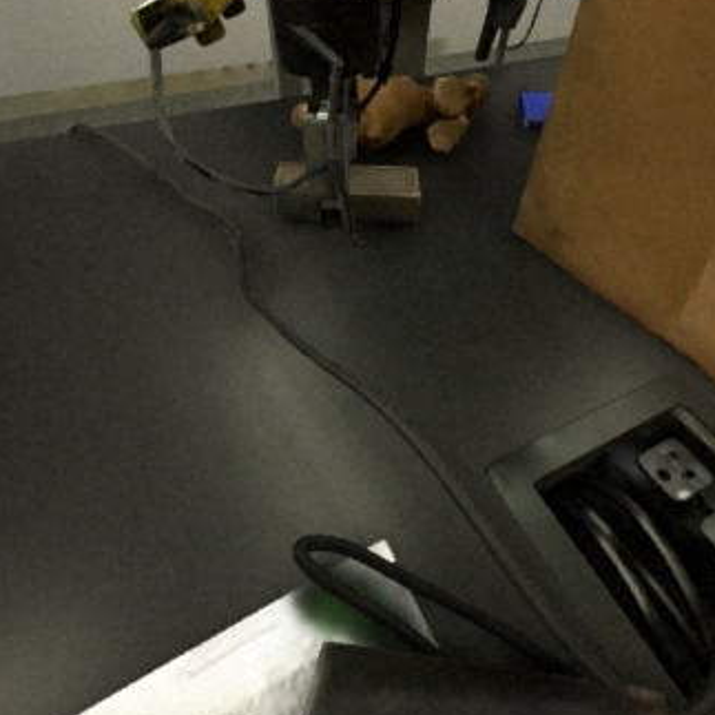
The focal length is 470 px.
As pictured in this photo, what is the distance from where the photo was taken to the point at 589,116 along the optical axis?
11.51 inches

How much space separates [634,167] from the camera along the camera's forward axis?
0.284 meters

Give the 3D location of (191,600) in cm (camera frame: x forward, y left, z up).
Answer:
(23.8, 7.5, -10.7)

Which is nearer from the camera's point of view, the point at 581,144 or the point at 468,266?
the point at 581,144

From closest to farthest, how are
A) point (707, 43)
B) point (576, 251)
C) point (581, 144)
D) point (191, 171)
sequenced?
point (707, 43) → point (581, 144) → point (576, 251) → point (191, 171)

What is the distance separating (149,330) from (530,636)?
0.284m

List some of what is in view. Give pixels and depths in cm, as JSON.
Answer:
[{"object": "brown moose plush", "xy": [446, 105], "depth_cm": 45.0}]

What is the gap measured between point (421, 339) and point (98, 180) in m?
0.365

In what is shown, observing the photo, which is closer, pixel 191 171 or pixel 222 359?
pixel 222 359

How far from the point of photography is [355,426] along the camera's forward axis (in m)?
0.292

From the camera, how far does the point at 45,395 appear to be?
304 mm

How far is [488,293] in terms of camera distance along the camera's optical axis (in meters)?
0.361

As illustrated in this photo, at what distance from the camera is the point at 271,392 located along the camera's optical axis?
1.003 ft

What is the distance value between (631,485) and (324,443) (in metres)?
0.176

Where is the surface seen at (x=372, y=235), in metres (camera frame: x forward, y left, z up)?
(0.404, -0.015, 0.110)

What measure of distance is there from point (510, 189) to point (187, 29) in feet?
1.077

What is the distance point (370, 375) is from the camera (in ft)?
1.030

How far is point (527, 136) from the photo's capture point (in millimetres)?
523
